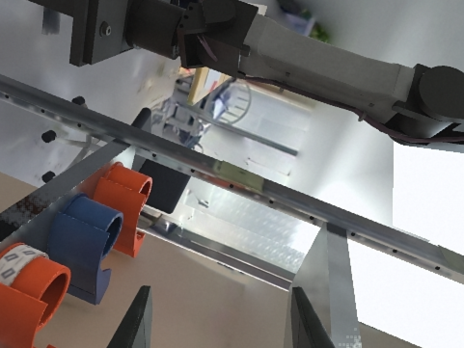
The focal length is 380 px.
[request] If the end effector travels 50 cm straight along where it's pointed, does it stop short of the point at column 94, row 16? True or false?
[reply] false
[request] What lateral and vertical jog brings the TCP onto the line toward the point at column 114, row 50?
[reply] left by 13 cm; up by 7 cm
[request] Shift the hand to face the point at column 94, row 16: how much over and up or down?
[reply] left by 13 cm; up by 10 cm
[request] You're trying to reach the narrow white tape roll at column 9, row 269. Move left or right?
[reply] left
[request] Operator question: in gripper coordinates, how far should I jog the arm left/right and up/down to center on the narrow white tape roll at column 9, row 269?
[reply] left by 22 cm; down by 14 cm
